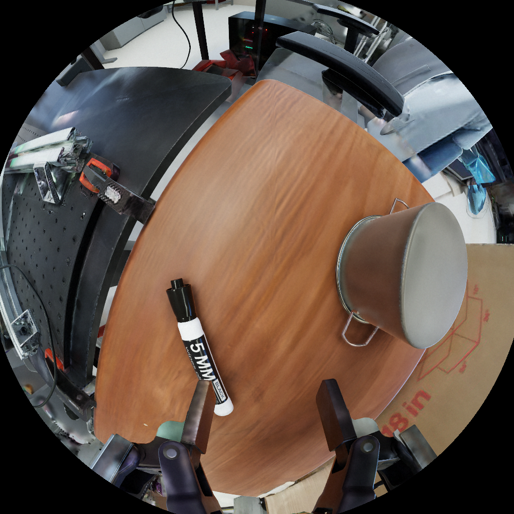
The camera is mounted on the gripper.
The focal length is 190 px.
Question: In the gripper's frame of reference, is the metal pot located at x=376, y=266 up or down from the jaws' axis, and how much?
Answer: 0.063 m up.

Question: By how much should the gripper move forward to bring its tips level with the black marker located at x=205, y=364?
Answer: 0.026 m.

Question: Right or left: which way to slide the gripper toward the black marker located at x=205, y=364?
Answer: Left.

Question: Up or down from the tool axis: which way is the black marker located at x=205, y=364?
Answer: Down.

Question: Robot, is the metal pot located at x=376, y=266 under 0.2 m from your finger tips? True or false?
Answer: True.

